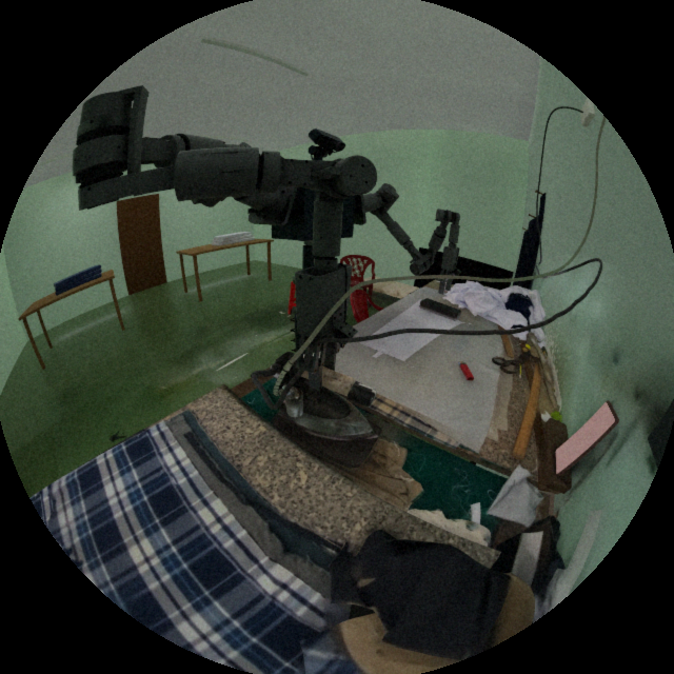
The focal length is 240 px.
Query: Estimate depth: the grey fabric strip @ [196, 456].
Result: 344 millimeters
Query: Estimate depth: the dark teal fabric strip @ [304, 541].
Result: 245 millimeters
Query: Estimate depth: the surface at [294, 408].
Result: 419 millimeters
Query: Estimate depth: the surface at [336, 585].
Result: 165 millimeters
